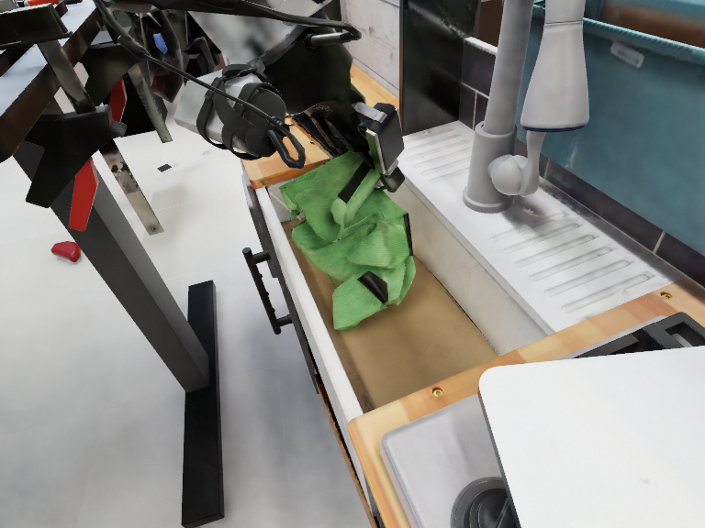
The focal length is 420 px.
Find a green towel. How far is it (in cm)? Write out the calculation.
Location: (346, 211)
Edges: (321, 165), (387, 305)
Span in pixels = √((387 − 321)² + (305 − 165)²) = 155 px
Physical span ≈ 15.2 cm
Distance = focal length × physical span / span in pixels = 420 × 15.2 / 155 = 41.2 cm
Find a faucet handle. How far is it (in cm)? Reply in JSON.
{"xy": [526, 170], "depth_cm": 34.0}
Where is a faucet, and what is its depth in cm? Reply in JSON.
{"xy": [567, 93], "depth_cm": 23.9}
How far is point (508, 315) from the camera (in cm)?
36.3
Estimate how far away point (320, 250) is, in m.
0.439
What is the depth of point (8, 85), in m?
0.358
